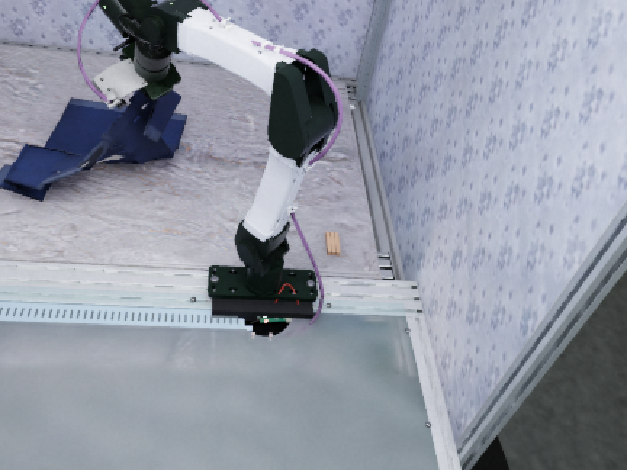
Relative to the camera, the dark blue cloth at <84, 132> sits at a depth of 141.8cm.
From the camera's viewpoint, the farther of the surface at <623, 430> and the surface at <408, 366> is the surface at <623, 430>.
The distance between the camera and the surface at <29, 406> comes out to 96.1cm.
Straight-line distance, the surface at <444, 303> to the dark blue cloth at <84, 132>: 86.1cm.
Relative to the camera, the surface at <183, 428> sits at a depth of 97.8cm.
Along the camera's viewing axis, the surface at <195, 180> is 137.8cm out.
Comparing the surface at <508, 386> and the surface at <444, 303>, the more distant object is the surface at <444, 303>.
Taking depth into account, the surface at <29, 406> and the surface at <195, 180> are 58.5cm apart.
